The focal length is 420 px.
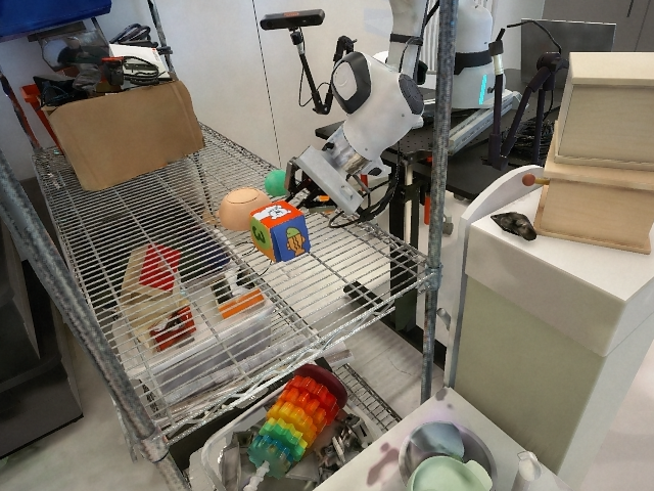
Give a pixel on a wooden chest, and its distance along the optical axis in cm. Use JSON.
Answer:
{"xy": [645, 114], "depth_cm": 48.5}

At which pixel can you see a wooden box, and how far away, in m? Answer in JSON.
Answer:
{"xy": [573, 191], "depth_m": 0.540}

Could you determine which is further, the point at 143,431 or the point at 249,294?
the point at 249,294

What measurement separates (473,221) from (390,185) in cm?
17.2

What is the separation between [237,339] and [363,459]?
25.91 inches

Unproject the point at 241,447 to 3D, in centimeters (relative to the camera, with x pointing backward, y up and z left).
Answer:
(-97.0, -46.2, 19.4)

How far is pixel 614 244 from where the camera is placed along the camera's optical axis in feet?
1.79

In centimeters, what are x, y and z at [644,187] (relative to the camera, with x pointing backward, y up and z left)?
(-49.2, 7.0, -38.7)

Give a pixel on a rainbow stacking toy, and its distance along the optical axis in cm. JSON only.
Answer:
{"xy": [264, 452], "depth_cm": 87.6}

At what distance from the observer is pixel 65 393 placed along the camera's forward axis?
1.30m

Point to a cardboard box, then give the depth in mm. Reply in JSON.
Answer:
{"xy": [142, 122], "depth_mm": 1187}

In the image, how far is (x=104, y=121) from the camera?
1136 mm

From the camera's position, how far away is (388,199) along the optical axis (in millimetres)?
745

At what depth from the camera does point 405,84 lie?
0.66 meters

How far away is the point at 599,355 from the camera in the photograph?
21.00 inches

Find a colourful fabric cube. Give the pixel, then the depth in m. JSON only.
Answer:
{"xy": [285, 230], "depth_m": 0.762}

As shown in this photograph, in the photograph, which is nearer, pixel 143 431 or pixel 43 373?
pixel 143 431

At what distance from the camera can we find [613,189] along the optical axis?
1.688ft

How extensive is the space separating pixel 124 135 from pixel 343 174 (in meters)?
0.73

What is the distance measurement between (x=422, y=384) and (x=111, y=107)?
1.05m

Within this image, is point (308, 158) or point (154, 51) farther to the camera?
point (154, 51)

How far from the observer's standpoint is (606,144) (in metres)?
0.52
